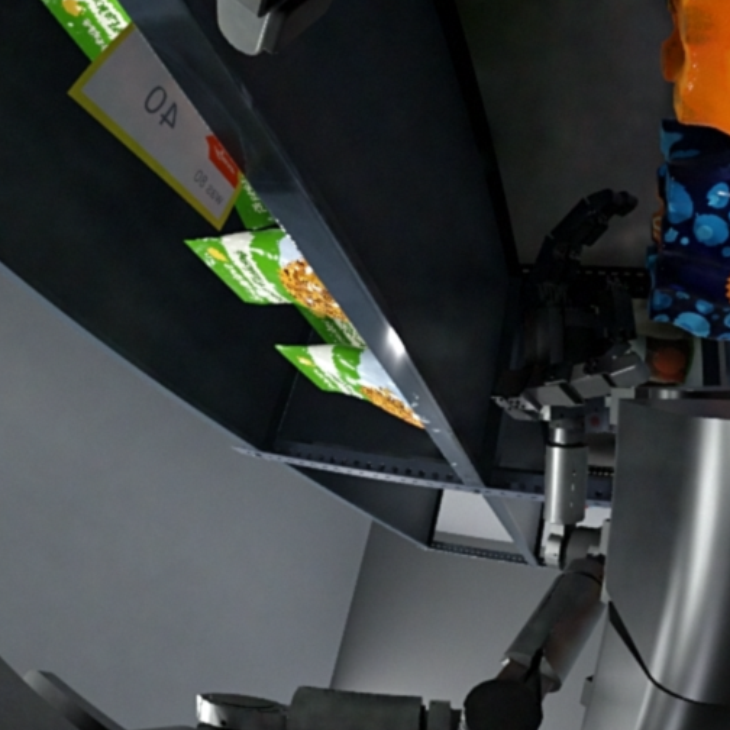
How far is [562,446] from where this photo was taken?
55.6cm

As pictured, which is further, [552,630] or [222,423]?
[222,423]

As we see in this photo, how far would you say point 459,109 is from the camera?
0.556 meters

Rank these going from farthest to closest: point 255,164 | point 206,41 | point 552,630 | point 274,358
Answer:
1. point 274,358
2. point 552,630
3. point 255,164
4. point 206,41

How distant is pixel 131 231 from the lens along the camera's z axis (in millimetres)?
602

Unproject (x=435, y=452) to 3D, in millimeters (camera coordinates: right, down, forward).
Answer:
(257, 323, 1859)

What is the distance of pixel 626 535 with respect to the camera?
0.046 m

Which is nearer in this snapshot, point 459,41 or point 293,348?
point 459,41

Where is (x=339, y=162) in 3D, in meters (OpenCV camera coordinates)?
(-0.018, -0.132, 0.318)

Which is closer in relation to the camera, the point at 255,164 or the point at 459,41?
the point at 255,164

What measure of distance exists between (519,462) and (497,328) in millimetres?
431

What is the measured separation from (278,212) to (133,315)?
1.454 feet

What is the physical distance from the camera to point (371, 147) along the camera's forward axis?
35.7 cm

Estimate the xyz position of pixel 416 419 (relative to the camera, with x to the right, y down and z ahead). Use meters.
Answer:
(0.060, 0.064, 0.597)

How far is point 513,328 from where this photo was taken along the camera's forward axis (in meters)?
0.821

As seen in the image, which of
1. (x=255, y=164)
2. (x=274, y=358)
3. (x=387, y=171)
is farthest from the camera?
(x=274, y=358)

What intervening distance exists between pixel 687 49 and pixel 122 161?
2.027ft

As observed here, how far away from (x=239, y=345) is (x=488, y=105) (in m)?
0.528

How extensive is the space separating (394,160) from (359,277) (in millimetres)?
154

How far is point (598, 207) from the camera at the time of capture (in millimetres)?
454

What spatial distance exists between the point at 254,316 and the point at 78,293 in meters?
0.348

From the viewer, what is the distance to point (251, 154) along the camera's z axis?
0.225 m

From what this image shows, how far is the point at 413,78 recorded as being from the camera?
42.1 cm
